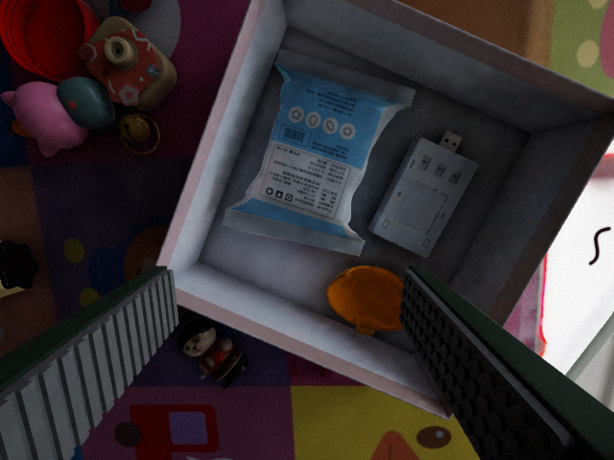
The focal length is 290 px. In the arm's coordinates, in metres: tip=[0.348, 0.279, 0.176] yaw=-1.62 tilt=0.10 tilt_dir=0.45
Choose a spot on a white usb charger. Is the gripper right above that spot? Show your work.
White usb charger: at (431, 198)
Where the gripper would land: (304, 237)
Error right in the image ≈ 0.090 m
Error up in the image ≈ 0.031 m
Image right, in the arm's axes = (cos(yaw), sin(yaw)) = (cos(-1.62), sin(-1.62)) = (-0.049, -0.999)
Image up, in the arm's axes = (-sin(yaw), cos(yaw)) = (0.999, -0.049)
Move = error right × image right + error up × image up = 0.090 × (-0.049, -0.999) + 0.031 × (0.999, -0.049) = (0.027, -0.091) m
Goal = tip + move = (0.348, 0.279) + (0.027, -0.091) = (0.375, 0.188) m
Length of the move = √(0.027² + (-0.091)²) = 0.095 m
Lined up (within 0.02 m)? 0.095 ≥ 0.02, so no
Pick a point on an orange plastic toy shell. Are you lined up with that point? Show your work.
Orange plastic toy shell: at (361, 298)
Where the gripper would land: (304, 237)
Error right in the image ≈ 0.045 m
Error up in the image ≈ -0.049 m
Image right, in the arm's axes = (cos(yaw), sin(yaw)) = (cos(-1.62), sin(-1.62)) = (-0.049, -0.999)
Image up, in the arm's axes = (-sin(yaw), cos(yaw)) = (0.999, -0.049)
Move = error right × image right + error up × image up = 0.045 × (-0.049, -0.999) + (-0.049) × (0.999, -0.049) = (-0.051, -0.043) m
Goal = tip + move = (0.348, 0.279) + (-0.051, -0.043) = (0.297, 0.236) m
Length of the move = √((-0.051)² + (-0.043)²) = 0.067 m
Lined up (within 0.02 m)? 0.067 ≥ 0.02, so no
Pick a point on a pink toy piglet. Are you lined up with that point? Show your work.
Pink toy piglet: at (93, 110)
Where the gripper would land: (304, 237)
Error right in the image ≈ -0.147 m
Error up in the image ≈ 0.092 m
Image right, in the arm's axes = (cos(yaw), sin(yaw)) = (cos(-1.62), sin(-1.62)) = (-0.049, -0.999)
Image up, in the arm's axes = (-sin(yaw), cos(yaw)) = (0.999, -0.049)
Move = error right × image right + error up × image up = -0.147 × (-0.049, -0.999) + 0.092 × (0.999, -0.049) = (0.099, 0.142) m
Goal = tip + move = (0.348, 0.279) + (0.099, 0.142) = (0.447, 0.421) m
Length of the move = √(0.099² + 0.142²) = 0.173 m
Lined up (within 0.02 m)? 0.173 ≥ 0.02, so no
